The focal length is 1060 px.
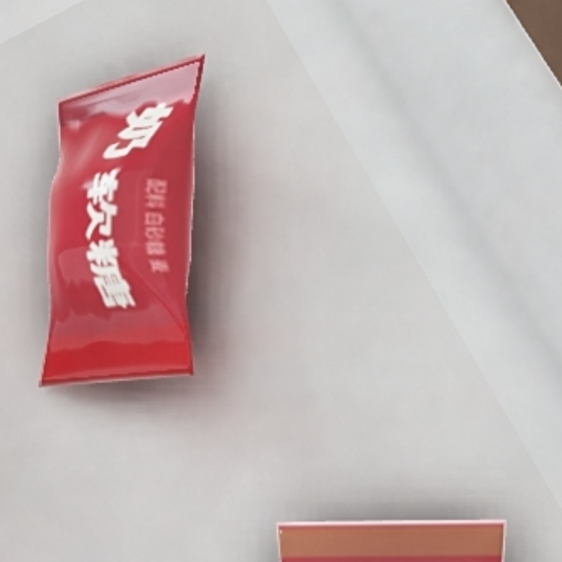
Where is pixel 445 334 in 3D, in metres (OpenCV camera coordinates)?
(0.024, 0.008, 0.153)

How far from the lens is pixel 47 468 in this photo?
15.6 cm

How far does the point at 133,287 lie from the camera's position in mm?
145

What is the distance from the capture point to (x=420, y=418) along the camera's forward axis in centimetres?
15.0

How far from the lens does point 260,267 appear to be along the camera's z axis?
0.16 meters

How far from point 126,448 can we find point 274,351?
0.03 metres

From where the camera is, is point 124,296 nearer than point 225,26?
Yes

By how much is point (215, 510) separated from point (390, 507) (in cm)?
2.5

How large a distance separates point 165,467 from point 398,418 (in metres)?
0.03

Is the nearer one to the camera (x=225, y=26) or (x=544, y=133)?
(x=544, y=133)

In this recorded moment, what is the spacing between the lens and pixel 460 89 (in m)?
0.16

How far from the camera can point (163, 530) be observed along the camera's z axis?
5.94 inches

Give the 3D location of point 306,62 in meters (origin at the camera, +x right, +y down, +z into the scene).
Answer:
(0.004, -0.034, 0.167)

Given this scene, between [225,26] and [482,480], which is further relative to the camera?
[225,26]

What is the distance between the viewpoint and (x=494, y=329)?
0.15 metres

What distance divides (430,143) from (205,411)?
0.05m

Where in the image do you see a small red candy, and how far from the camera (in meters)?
[145, 215], 0.145 meters

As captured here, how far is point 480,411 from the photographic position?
14.9 centimetres
